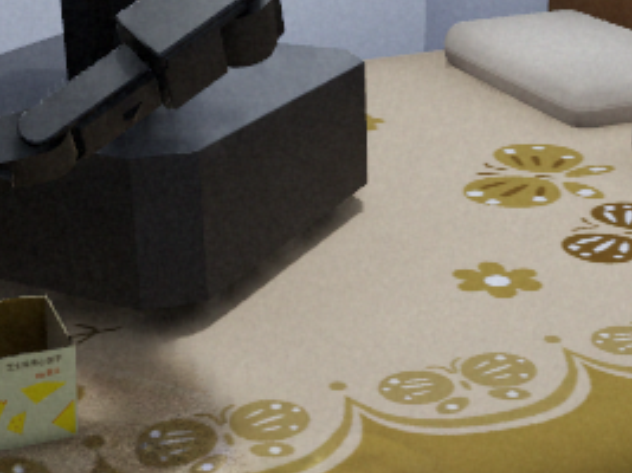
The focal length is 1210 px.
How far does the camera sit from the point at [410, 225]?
It's about 1.93m away.
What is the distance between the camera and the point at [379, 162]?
Somewhere near 2.22m.
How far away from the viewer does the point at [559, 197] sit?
Depth: 2.02m.
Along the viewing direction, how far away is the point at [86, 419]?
Looks like 1.41m.
